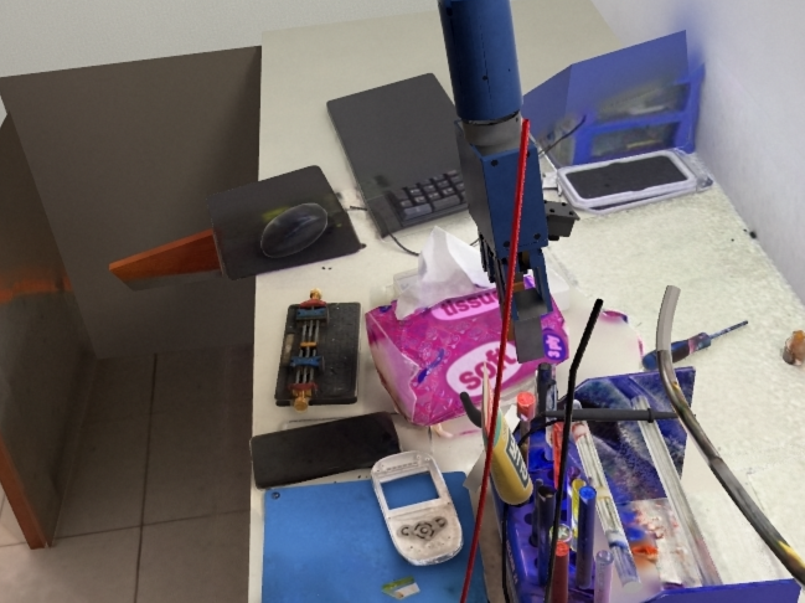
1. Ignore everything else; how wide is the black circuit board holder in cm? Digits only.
9.6
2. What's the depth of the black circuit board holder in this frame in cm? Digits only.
107.0
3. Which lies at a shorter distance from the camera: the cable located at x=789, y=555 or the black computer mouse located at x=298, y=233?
cable
